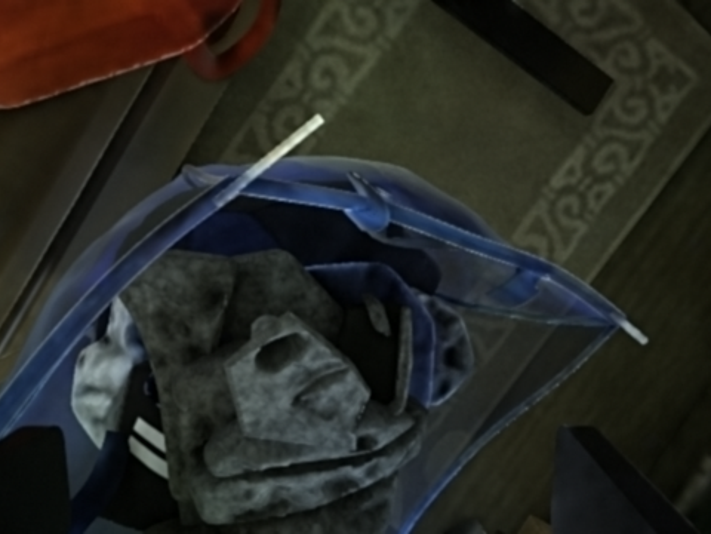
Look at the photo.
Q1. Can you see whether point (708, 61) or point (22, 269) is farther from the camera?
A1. I think point (708, 61).

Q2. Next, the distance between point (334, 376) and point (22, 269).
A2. ~39 cm

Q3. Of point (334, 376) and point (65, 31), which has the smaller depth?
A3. The nearer one is point (334, 376).

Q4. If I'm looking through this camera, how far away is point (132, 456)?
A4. Depth: 46 cm.

